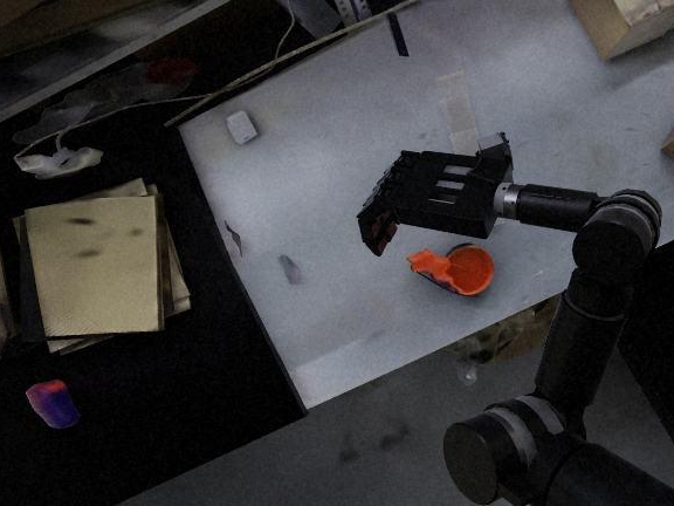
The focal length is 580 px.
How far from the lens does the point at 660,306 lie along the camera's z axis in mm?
1347

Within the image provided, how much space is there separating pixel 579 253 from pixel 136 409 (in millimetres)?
879

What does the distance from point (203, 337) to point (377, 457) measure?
968 mm

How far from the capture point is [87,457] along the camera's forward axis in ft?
3.732

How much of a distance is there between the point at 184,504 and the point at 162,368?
41.73 inches

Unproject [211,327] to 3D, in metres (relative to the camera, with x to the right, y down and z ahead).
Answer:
(-0.233, 0.139, 1.106)

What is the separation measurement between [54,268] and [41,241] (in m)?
0.056

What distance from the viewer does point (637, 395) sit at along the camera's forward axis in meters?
1.705

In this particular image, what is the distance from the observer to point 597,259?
1.865 feet

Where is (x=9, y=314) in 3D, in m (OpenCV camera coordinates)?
(-0.601, 0.113, 1.123)

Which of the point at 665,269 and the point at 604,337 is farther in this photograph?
the point at 665,269

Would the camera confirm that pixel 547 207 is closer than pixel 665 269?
Yes

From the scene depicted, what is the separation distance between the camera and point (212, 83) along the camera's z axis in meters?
1.340

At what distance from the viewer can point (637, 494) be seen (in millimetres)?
549

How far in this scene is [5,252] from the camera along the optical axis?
1.201 metres

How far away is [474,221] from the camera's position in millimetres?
711

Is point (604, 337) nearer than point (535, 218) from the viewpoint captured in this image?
Yes
